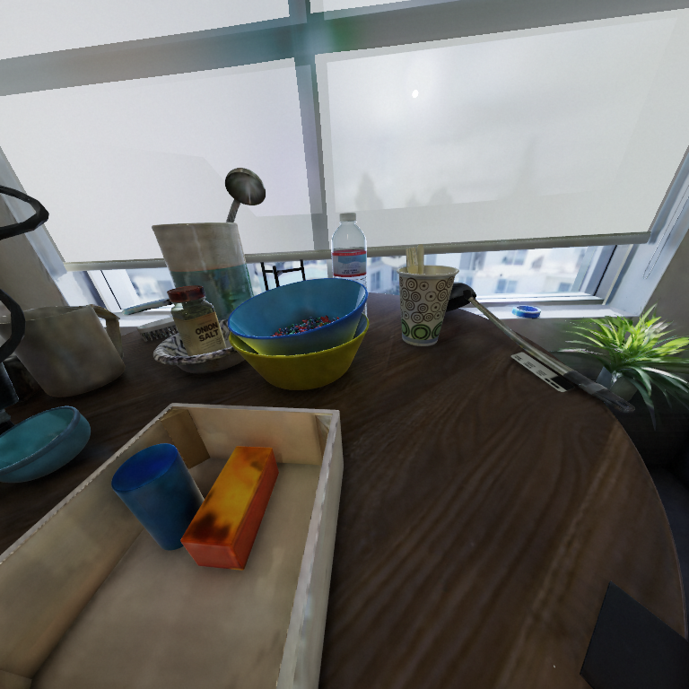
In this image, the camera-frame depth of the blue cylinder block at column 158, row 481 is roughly 0.12 m.
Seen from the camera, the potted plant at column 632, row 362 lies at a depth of 0.73 m.
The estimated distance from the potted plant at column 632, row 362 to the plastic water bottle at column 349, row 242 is 0.99 m.
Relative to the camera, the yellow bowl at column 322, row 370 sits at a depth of 0.25 m.
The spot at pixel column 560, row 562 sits 0.13 m from the camera.
